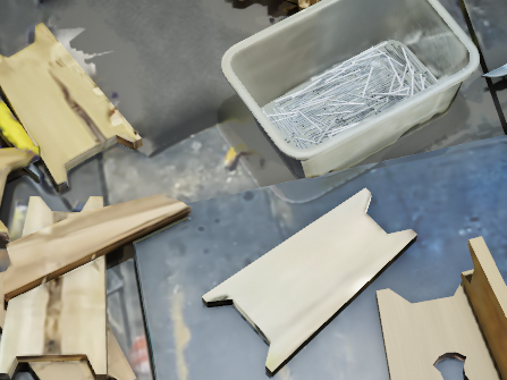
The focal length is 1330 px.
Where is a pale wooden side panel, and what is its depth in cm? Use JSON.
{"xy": [354, 248], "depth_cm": 101.5}
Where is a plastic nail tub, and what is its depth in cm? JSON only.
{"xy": [273, 57], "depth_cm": 108.7}
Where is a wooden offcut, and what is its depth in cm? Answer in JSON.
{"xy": [74, 376], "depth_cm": 99.2}
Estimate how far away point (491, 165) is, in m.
1.06
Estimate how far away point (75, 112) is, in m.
1.11
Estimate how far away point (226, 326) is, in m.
1.00
